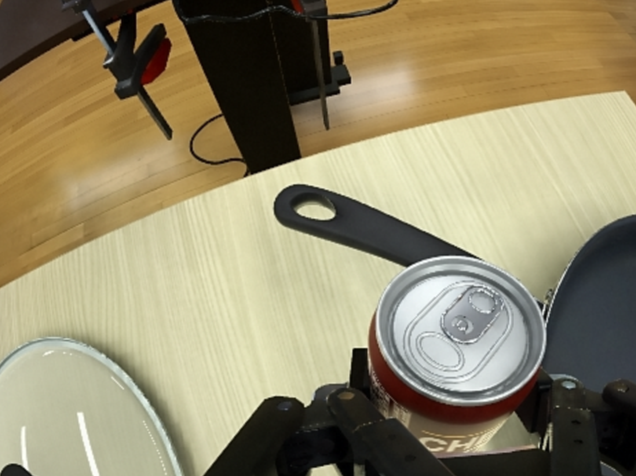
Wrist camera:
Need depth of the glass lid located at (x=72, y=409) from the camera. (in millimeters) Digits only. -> 244
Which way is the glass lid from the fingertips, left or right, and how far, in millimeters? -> 267 to the left
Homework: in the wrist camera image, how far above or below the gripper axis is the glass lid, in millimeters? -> 82 down
